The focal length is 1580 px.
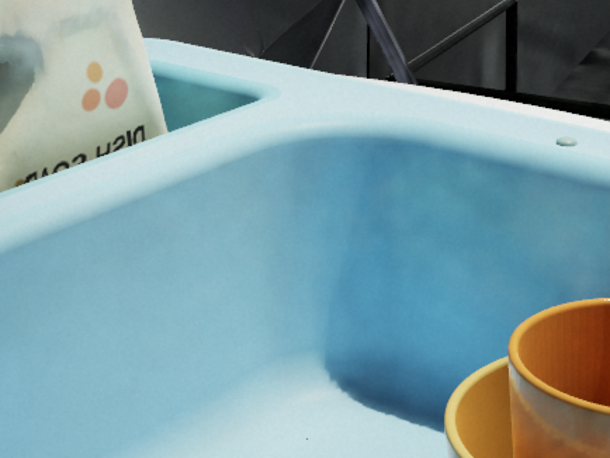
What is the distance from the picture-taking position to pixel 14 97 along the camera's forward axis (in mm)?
304

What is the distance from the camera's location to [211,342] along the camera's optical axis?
1.039 feet

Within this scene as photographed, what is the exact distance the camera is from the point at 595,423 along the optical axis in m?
0.218

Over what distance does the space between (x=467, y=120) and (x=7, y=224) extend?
10.3cm

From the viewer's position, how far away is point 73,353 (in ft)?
0.938

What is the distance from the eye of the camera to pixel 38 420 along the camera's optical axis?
0.282m

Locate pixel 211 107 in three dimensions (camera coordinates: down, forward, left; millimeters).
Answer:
(-27, 356, 21)

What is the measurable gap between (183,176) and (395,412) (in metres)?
0.071

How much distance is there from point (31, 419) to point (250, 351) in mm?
60

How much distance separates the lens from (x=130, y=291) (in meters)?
0.295

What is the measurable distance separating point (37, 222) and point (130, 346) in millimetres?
35

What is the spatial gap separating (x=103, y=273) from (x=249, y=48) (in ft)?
2.424

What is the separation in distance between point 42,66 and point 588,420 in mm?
135

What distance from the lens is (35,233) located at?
27.3 cm

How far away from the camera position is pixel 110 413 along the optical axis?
296 mm

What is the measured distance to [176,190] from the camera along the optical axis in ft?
0.985

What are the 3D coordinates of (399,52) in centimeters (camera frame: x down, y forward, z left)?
(-14.0, 125.1, -7.5)

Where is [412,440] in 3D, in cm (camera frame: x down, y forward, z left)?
(4.3, 32.1, -2.2)
